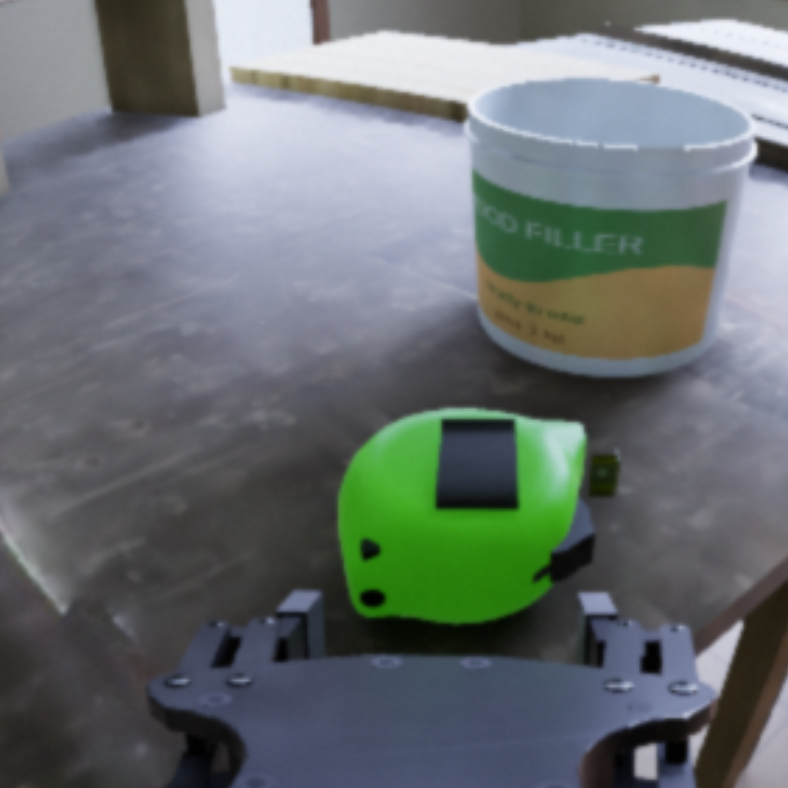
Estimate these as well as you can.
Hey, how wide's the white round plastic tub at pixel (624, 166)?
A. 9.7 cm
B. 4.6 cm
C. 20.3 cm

A

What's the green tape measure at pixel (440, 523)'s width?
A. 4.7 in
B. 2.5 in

B

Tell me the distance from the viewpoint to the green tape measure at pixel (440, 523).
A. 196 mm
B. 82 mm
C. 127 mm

A

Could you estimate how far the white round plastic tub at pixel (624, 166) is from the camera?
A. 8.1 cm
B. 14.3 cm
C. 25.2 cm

C

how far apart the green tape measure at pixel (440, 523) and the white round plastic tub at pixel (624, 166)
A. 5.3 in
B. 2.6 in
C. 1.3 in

A

